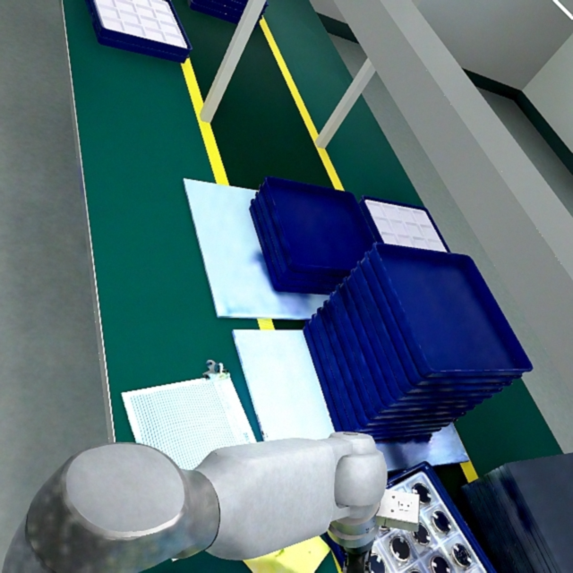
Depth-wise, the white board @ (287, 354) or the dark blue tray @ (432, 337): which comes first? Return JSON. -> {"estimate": "dark blue tray"}
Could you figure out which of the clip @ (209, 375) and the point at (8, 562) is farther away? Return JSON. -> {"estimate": "clip @ (209, 375)"}
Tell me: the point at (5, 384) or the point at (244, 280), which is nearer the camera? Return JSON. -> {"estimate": "point at (244, 280)"}
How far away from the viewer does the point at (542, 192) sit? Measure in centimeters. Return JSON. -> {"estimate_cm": 44.2}
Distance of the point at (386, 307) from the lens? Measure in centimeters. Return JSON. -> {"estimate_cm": 105.0}
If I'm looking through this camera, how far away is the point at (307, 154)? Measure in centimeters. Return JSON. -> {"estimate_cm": 180.6}
